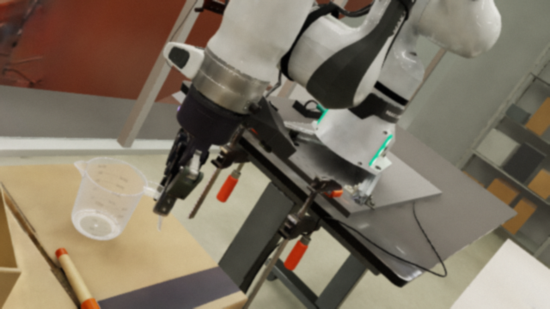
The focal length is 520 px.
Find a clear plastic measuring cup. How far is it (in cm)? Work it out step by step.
Pixel: (117, 198)
Opposite edges: (115, 236), (119, 160)
Apparent size = sqrt((119 - 115)^2 + (236 - 160)^2) = 76 px
True size ≈ 10.1 cm
Distance from the camera = focal length * true size / apparent size = 520 * 10.1 / 76 = 69.1 cm
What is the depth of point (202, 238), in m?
2.175
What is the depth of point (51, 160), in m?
2.072
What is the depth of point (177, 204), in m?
2.297
